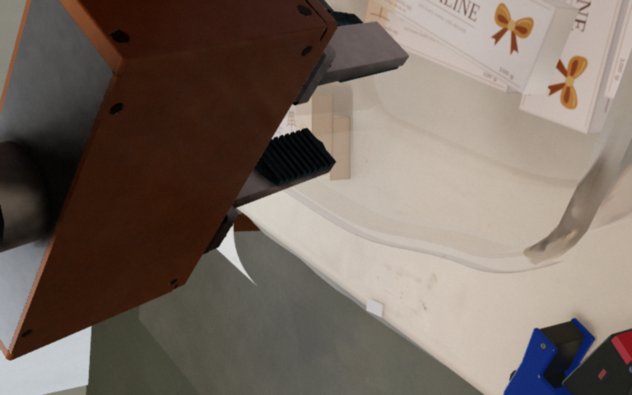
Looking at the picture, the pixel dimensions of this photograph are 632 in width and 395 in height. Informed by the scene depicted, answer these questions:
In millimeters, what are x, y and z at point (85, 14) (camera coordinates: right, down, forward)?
(-61, -49, 214)

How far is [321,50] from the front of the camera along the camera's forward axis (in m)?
0.27

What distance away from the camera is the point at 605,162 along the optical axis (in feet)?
0.99

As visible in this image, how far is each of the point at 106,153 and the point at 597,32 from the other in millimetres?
305

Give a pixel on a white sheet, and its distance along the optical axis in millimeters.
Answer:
[229, 241], 880 millimeters

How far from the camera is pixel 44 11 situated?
22.7 cm

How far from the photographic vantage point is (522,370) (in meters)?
0.48

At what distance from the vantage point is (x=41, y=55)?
234 millimetres

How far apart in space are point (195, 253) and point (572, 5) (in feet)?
0.85

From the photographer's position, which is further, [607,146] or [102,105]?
[607,146]

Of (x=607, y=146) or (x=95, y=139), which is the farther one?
(x=607, y=146)

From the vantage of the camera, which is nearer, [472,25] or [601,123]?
[601,123]

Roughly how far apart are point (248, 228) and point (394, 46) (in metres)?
1.72

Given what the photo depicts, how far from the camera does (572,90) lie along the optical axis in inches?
17.95

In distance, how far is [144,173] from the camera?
261 mm

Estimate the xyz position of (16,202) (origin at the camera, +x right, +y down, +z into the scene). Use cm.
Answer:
(-9.2, 0.1, 24.6)

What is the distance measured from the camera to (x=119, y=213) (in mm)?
272

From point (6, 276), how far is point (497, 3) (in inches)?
12.47
